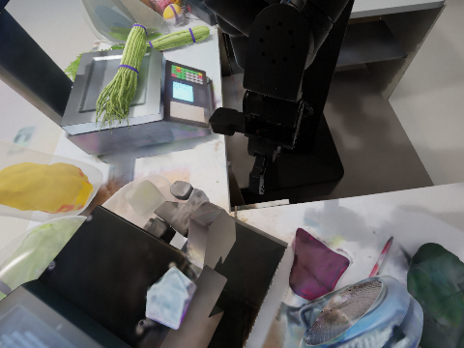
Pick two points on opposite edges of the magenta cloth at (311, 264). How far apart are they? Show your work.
Physical size ~ 15.0 cm
Edge pixels: (293, 292), (324, 245)
Size in the image = sqrt((324 - 293)**2 + (292 - 245)**2) = 56 px
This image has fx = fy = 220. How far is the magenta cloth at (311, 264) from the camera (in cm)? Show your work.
Depth = focal length * physical size / size in the image = 220 * 15.0 / 56 = 58.9 cm
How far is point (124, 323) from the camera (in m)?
0.232
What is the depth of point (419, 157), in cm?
158.4
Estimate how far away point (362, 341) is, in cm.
33.2
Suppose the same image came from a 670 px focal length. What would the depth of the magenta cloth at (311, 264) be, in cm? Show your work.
Depth = focal length * physical size / size in the image = 670 * 15.0 / 56 = 179.5 cm
